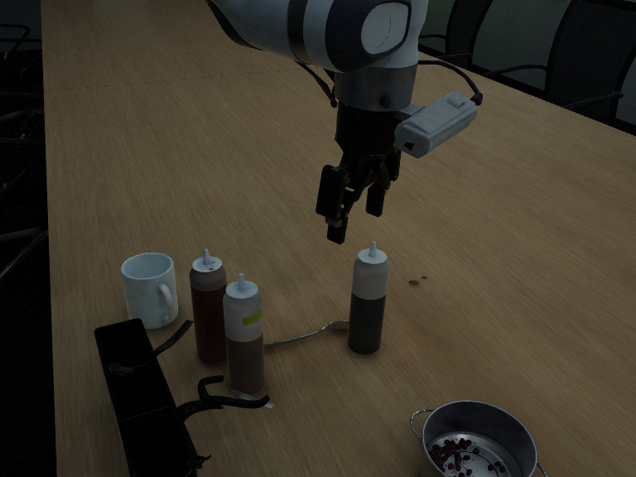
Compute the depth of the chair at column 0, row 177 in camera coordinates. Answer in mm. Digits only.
2173
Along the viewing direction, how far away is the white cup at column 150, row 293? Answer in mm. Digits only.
870
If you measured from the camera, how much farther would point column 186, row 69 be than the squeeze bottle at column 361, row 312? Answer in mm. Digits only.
1472
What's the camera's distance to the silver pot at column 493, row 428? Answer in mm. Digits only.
709
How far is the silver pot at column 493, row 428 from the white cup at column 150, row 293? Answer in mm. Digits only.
494
